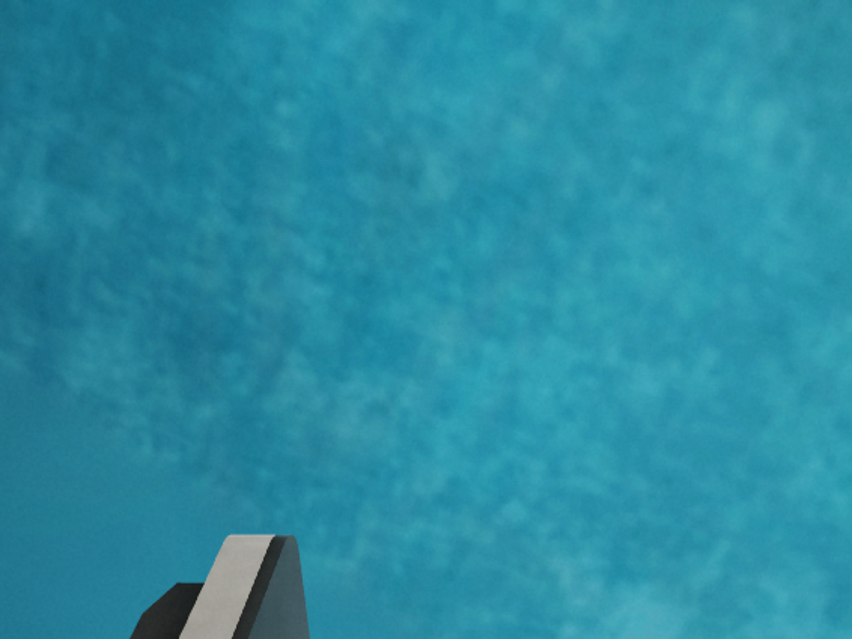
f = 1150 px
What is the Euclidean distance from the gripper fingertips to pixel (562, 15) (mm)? 247 millimetres
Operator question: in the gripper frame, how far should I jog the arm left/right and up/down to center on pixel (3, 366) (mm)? 208 millimetres to the left, then 104 millimetres down
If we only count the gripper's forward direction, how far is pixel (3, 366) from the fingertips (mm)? 252 millimetres
